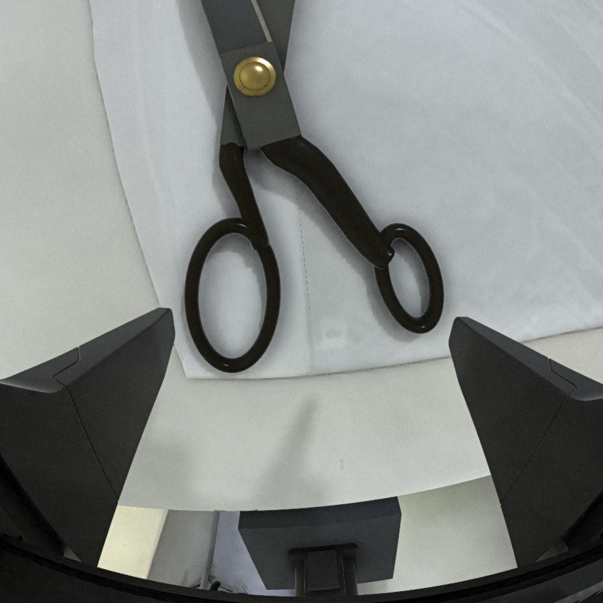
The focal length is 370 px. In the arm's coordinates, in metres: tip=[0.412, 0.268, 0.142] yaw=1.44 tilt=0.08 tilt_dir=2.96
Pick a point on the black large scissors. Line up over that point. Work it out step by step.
Black large scissors: pixel (265, 15)
Where the gripper would land: (307, 257)
Offset right in the picture ≈ -0.023 m
Offset up in the picture ≈ 0.114 m
Picture right, in the arm's axes = (cos(yaw), sin(yaw)) = (cos(1.44), sin(1.44)) = (0.130, 0.991)
Picture up, in the arm's axes = (-sin(yaw), cos(yaw)) = (-0.991, 0.130)
Move = offset right × picture right + offset up × picture up = -0.023 × (0.130, 0.991) + 0.114 × (-0.991, 0.130) = (-0.116, -0.008) m
New position = tip + move = (0.412, 0.268) + (-0.116, -0.008) = (0.296, 0.260) m
Distance to move = √((-0.116)² + (-0.008)²) = 0.116 m
Lined up before the move (within 0.02 m)? 0.116 ≥ 0.02, so no
